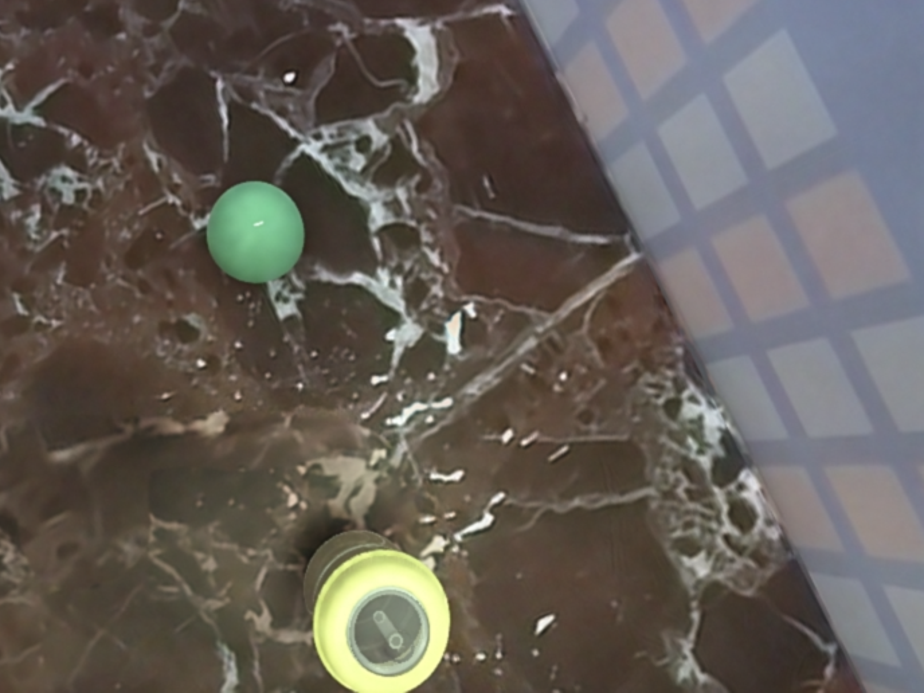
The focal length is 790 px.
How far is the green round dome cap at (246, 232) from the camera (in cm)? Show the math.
Real size ≈ 5.7 cm
Edge pixels: (207, 232), (303, 232)
Size in pixels = 303 − 207 = 96 px
Depth = focal length × real size / size in pixels = 790 × 5.7 / 96 = 46.9 cm
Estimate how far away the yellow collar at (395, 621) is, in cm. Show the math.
Real size ≈ 6.3 cm
Edge pixels: (312, 621), (449, 621)
Size in pixels = 449 − 312 = 137 px
Depth = focal length × real size / size in pixels = 790 × 6.3 / 137 = 36.3 cm
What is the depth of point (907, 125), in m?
0.348
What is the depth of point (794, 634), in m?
0.523
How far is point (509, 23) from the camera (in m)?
0.563
